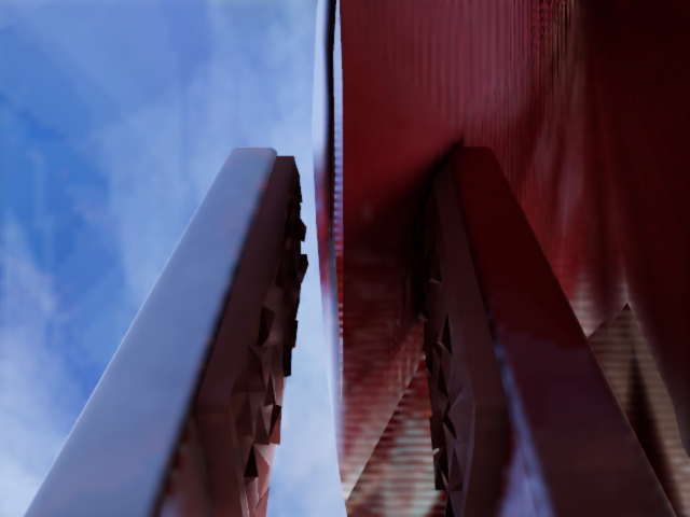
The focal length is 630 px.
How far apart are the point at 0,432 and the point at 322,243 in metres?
0.087

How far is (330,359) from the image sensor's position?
0.060 metres

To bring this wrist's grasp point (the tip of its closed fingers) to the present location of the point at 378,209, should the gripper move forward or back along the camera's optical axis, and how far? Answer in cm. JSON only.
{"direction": "back", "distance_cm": 2.4}

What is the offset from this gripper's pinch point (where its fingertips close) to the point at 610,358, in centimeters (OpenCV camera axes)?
(5.0, 2.4, 4.7)

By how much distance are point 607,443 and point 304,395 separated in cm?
17.3

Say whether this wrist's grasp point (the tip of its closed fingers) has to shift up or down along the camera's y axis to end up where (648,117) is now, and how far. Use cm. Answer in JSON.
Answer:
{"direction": "up", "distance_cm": 2.4}

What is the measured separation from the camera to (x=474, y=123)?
76 mm

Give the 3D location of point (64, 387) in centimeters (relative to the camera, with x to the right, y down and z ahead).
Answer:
(-5.7, 2.6, 13.0)

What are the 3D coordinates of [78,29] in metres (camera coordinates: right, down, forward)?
(-0.060, -0.052, 0.144)

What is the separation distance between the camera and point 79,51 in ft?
0.473

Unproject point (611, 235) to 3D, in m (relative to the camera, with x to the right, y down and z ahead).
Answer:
(0.054, -0.005, 0.128)

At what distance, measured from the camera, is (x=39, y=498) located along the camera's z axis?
0.032 m

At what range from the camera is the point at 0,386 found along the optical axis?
0.116m

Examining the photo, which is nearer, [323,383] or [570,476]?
[570,476]

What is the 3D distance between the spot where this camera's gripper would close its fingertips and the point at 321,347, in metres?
0.138

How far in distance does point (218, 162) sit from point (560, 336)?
0.487 feet

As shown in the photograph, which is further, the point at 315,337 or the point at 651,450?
the point at 315,337

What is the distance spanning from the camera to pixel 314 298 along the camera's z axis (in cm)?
21.0

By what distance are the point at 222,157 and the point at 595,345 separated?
11.0cm

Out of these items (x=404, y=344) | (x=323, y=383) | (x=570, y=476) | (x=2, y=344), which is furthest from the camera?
(x=323, y=383)

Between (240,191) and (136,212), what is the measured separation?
0.340 ft

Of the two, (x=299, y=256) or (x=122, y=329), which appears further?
(x=122, y=329)

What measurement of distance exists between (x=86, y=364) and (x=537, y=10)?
0.112 m

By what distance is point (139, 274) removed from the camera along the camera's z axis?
15.7 centimetres

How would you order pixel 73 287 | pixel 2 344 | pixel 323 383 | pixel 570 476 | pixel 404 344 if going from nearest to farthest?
1. pixel 570 476
2. pixel 404 344
3. pixel 2 344
4. pixel 73 287
5. pixel 323 383

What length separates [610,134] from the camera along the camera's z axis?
0.431ft

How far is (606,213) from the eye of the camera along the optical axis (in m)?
0.128
